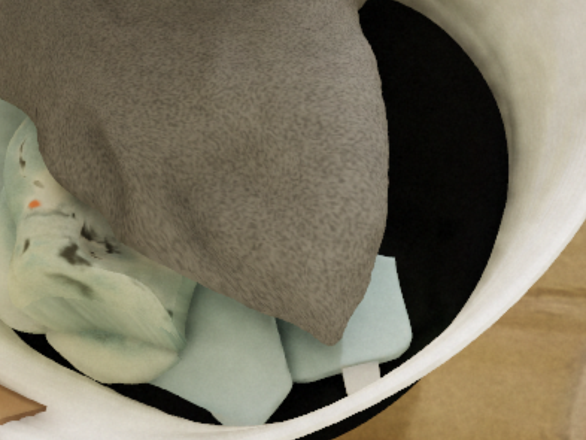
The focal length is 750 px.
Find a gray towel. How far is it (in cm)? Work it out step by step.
Position in the image: (264, 134)
Endpoints: (37, 140), (388, 143)
Apparent size = √((388 - 37)² + (143 - 140)²) = 351 px
True size ≈ 17.7 cm
Depth = focal length · true size / apparent size = 750 · 17.7 / 351 = 37.8 cm
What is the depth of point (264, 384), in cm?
41.6
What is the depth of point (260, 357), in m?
0.419
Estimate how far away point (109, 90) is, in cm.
35.2
